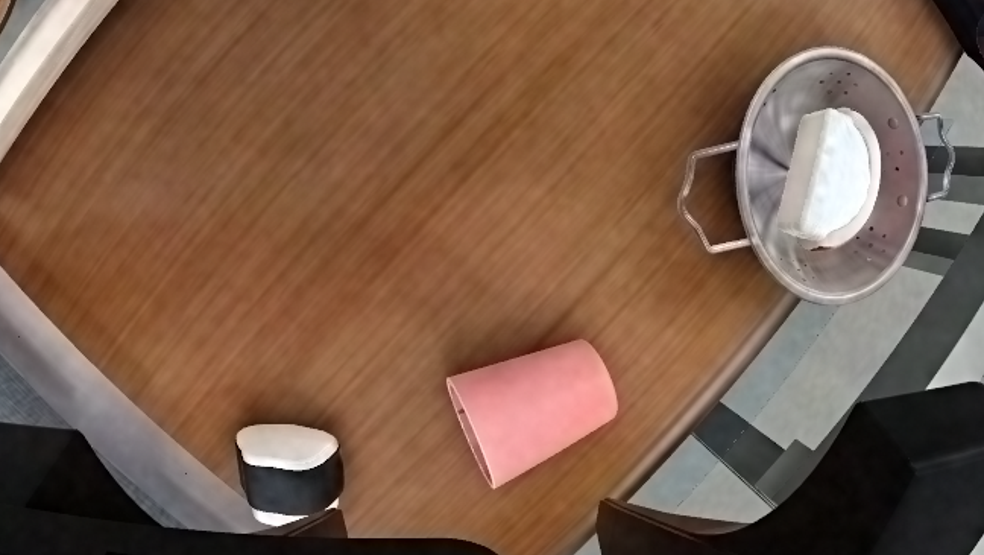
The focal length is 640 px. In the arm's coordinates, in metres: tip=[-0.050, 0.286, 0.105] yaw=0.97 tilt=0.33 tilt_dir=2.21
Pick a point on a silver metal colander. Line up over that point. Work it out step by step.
Silver metal colander: at (763, 154)
Spot straight below the gripper: (441, 397)
Error right in the image ≈ 0.132 m
Error up in the image ≈ 0.090 m
Image right, in the arm's axes = (cos(yaw), sin(yaw)) = (cos(0.97), sin(0.97)) = (0.565, 0.825)
Image up, in the arm's axes = (-sin(yaw), cos(yaw)) = (-0.825, 0.565)
Move = error right · image right + error up · image up = 0.132 · (0.565, 0.825) + 0.090 · (-0.825, 0.565) = (0.000, 0.160) m
Target = tip + move = (-0.050, 0.286) + (0.000, 0.160) = (-0.050, 0.446) m
Distance to move = √(0.000² + 0.160²) = 0.160 m
Lined up to begin with (within 0.02 m)? 0.160 ≥ 0.02, so no
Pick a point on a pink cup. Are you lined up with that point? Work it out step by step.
Pink cup: at (551, 391)
Spot straight below the gripper: (441, 397)
Error right in the image ≈ 0.035 m
Error up in the image ≈ 0.012 m
Image right, in the arm's axes = (cos(yaw), sin(yaw)) = (cos(0.97), sin(0.97)) = (0.565, 0.825)
Image up, in the arm's axes = (-sin(yaw), cos(yaw)) = (-0.825, 0.565)
Move = error right · image right + error up · image up = 0.035 · (0.565, 0.825) + 0.012 · (-0.825, 0.565) = (0.010, 0.036) m
Target = tip + move = (-0.050, 0.286) + (0.010, 0.036) = (-0.040, 0.322) m
Distance to move = √(0.010² + 0.036²) = 0.037 m
Lined up (within 0.02 m)? 0.037 ≥ 0.02, so no
